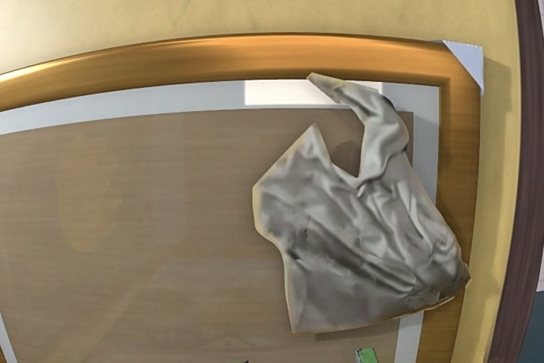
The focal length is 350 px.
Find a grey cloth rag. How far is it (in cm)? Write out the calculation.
Pixel: (349, 262)
Edge pixels: (257, 230), (416, 175)
Size in pixels = √((416 − 257)² + (230 − 175)²) = 168 px
Physical size ≈ 11.1 cm
Distance = focal length × physical size ÷ size in pixels = 350 × 11.1 ÷ 168 = 23.1 cm
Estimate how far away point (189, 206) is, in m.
0.23
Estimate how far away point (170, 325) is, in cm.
25.3
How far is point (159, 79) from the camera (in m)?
0.21
